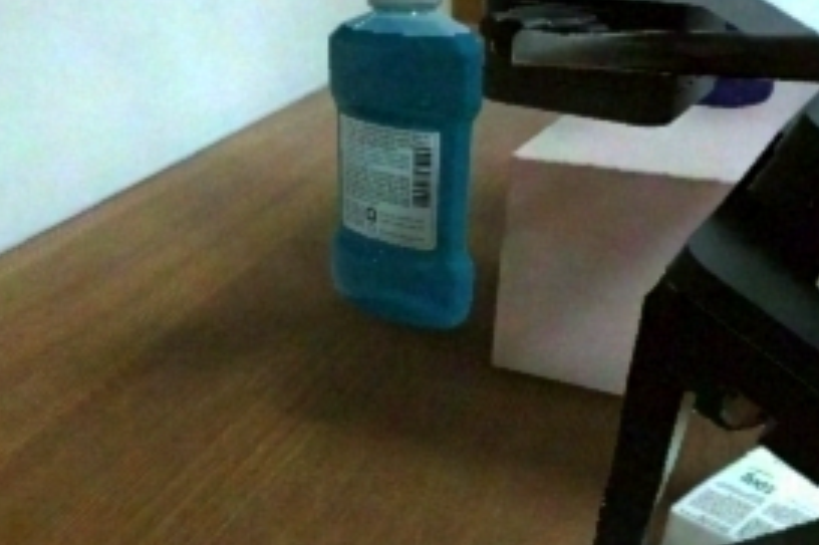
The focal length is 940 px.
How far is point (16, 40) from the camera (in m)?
0.53
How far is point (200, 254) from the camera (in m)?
0.54
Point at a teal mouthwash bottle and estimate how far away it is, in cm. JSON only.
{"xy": [404, 272], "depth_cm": 43.0}
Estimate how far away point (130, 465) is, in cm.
35.2
